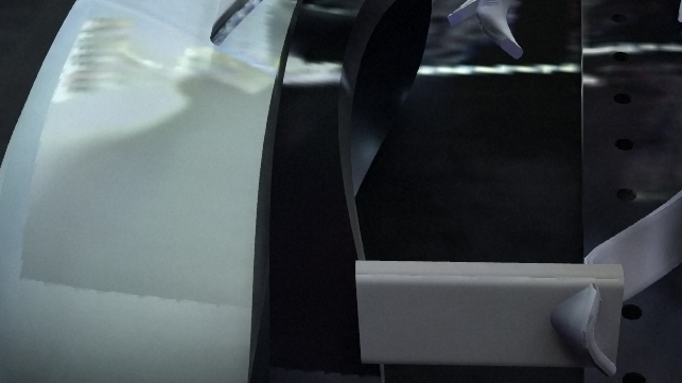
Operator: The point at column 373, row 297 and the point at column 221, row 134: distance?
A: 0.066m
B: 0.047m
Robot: A
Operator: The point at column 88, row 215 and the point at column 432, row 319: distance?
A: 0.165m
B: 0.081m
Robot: B
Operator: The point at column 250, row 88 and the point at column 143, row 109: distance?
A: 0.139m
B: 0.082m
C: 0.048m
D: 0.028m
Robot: D
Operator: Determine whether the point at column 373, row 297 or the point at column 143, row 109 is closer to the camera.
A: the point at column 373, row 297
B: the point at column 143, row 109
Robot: A
